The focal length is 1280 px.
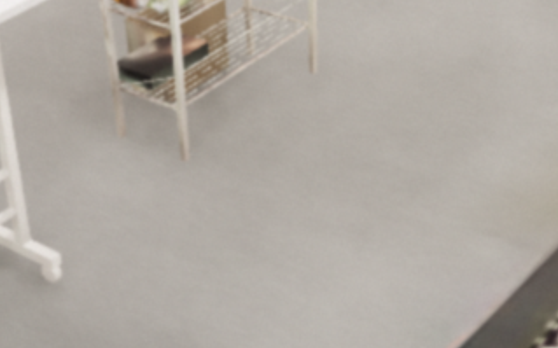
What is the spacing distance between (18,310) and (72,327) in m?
0.155

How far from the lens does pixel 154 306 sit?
2.984 m

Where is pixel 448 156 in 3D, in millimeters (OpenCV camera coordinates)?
(449, -47, 3498)

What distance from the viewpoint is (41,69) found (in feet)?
13.196

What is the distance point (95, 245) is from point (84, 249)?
0.029 m

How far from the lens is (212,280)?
306.3 centimetres

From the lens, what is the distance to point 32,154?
11.750ft

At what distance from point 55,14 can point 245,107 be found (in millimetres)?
962

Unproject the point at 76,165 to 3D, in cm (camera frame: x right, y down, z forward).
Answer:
(-56.1, -2.4, 352.6)

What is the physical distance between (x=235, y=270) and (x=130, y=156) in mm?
619

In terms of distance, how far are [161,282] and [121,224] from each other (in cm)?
27.6

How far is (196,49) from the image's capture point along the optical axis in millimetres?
3623

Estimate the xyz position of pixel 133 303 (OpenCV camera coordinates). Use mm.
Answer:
(-340, 304, 2997)

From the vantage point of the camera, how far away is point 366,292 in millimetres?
3009

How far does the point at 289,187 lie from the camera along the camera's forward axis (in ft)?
11.134

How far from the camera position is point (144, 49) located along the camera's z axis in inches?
142.88

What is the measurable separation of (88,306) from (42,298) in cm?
12.0

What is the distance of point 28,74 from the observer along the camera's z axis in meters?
3.995
